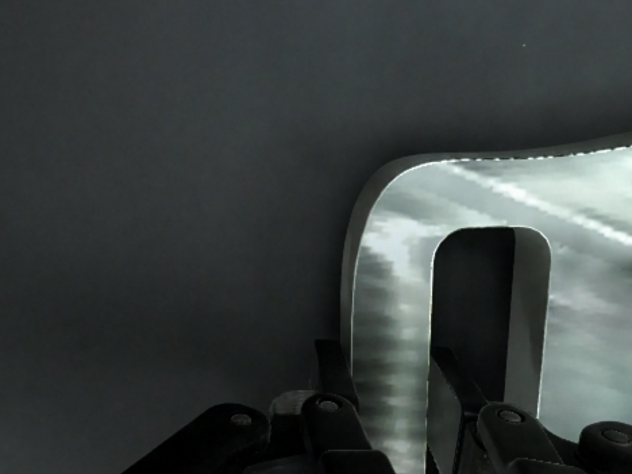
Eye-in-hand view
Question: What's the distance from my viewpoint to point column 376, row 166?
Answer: 0.167 metres

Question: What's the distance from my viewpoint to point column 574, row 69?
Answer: 0.165 metres

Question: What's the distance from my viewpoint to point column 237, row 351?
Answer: 0.177 metres

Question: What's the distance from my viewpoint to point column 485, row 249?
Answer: 0.174 metres

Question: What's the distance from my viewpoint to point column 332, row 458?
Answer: 0.095 metres

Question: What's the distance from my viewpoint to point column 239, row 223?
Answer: 0.168 metres

